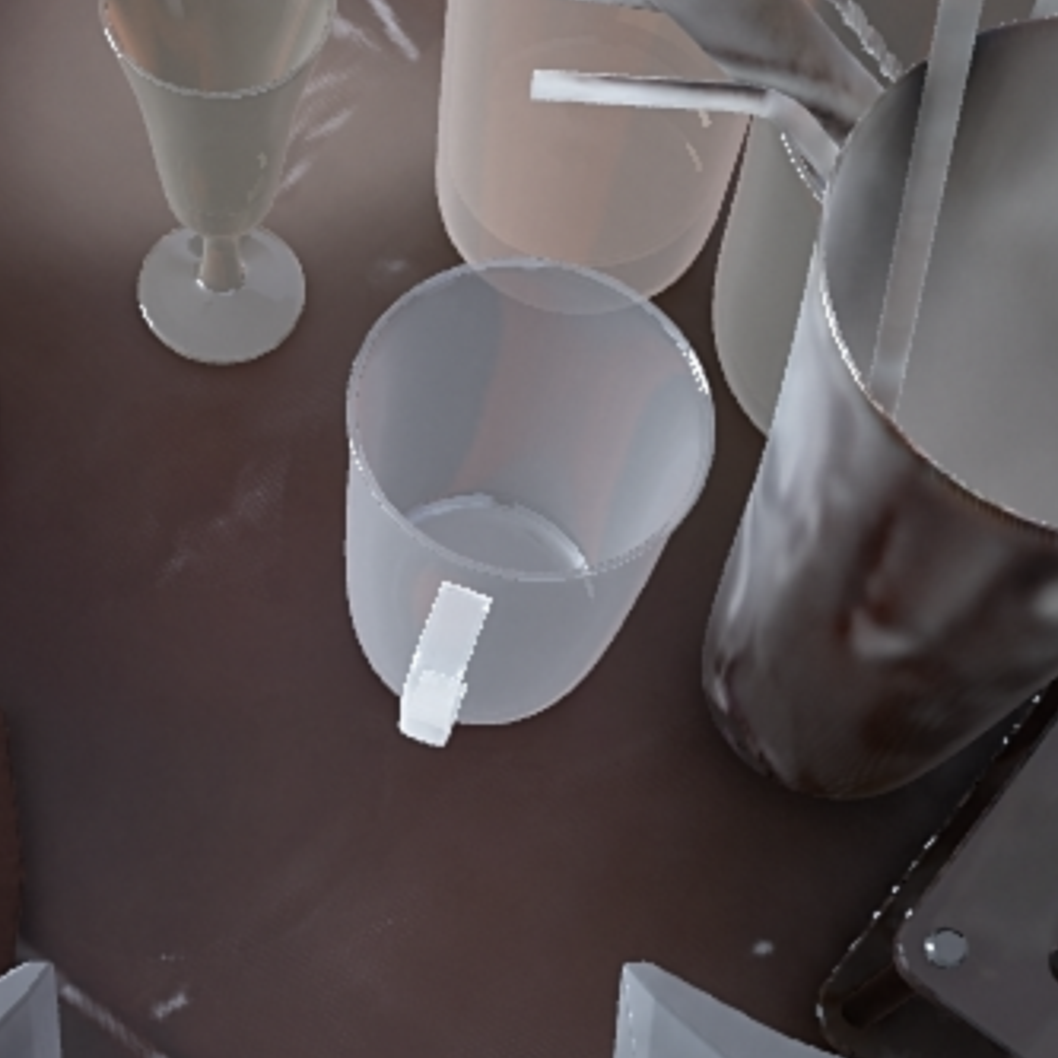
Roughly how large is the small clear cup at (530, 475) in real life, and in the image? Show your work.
Physical size ≈ 9.9 cm
Endpoints: (530, 257), (530, 714)
Size in pixels = 714 - 257 = 457 px
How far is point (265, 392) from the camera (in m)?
0.470
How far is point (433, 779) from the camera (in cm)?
43.7
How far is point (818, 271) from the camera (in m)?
0.285
